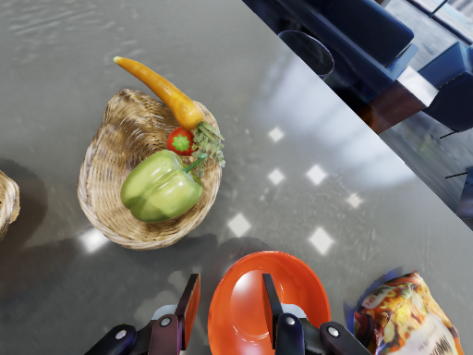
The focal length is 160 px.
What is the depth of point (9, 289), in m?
0.17
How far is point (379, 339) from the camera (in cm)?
21.0
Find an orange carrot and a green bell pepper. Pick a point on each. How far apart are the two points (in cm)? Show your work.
Orange carrot: pixel (191, 111), depth ~ 21.5 cm
Green bell pepper: pixel (152, 194), depth ~ 16.7 cm
Difference across the image ~ 11.0 cm
Depth difference = 21.5 - 16.7 = 4.8 cm
Straight-line distance = sqrt(difference across the image**2 + depth difference**2) = sqrt(11.0**2 + 4.8**2) = 12.0 cm
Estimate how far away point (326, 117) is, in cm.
39.6
